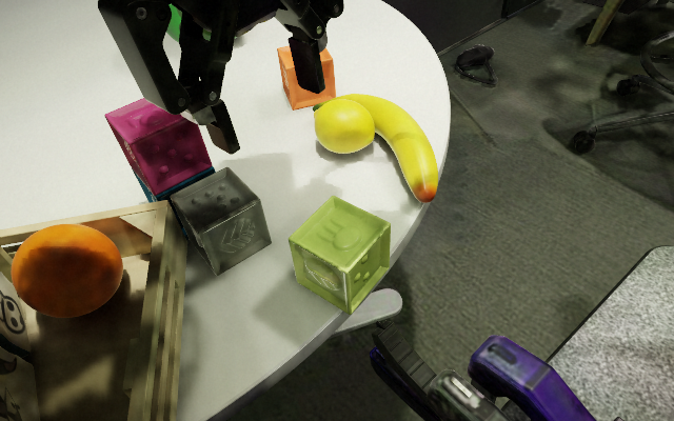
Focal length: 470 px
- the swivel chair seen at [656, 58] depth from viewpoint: 54 inches
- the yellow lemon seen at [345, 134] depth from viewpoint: 18 inches
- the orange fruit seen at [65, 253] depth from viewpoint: 12 inches
